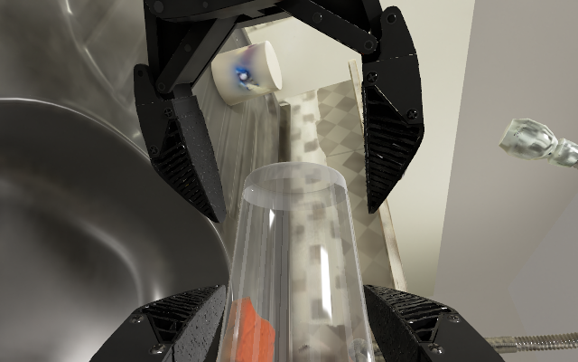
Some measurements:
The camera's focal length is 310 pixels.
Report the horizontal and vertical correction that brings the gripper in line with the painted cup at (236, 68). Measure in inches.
3.1 in to the left and 7.9 in up to line up with the painted cup.
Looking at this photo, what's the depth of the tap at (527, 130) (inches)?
Around 11.8 in.
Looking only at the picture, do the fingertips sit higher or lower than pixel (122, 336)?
The fingertips are higher in the picture.
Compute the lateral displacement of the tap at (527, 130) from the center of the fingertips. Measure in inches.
Around 9.0 in to the right.
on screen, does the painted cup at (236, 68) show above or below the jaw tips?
The painted cup at (236, 68) appears above the jaw tips in the photo.
